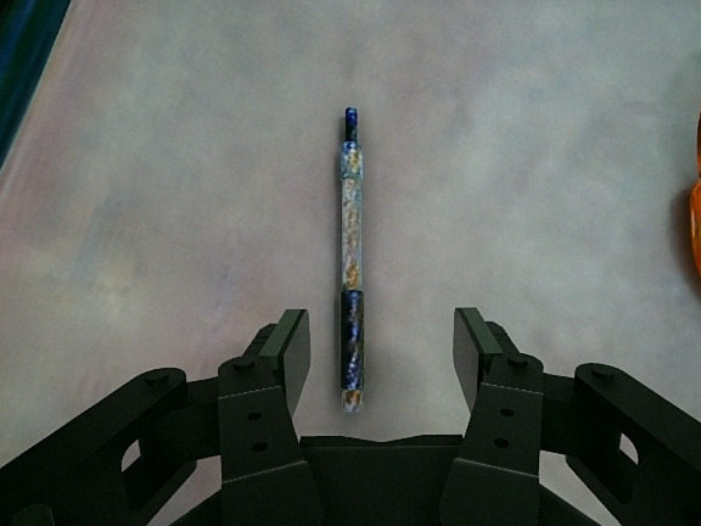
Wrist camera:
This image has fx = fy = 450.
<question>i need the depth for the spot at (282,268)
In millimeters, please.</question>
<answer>213 millimeters</answer>
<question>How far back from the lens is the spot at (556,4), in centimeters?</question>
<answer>23.5 centimeters</answer>
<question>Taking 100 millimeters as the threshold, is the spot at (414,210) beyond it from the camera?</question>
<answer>Yes</answer>
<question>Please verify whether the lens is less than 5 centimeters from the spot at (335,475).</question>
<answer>No</answer>
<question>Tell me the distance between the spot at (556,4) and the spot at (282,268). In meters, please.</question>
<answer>0.202 meters</answer>
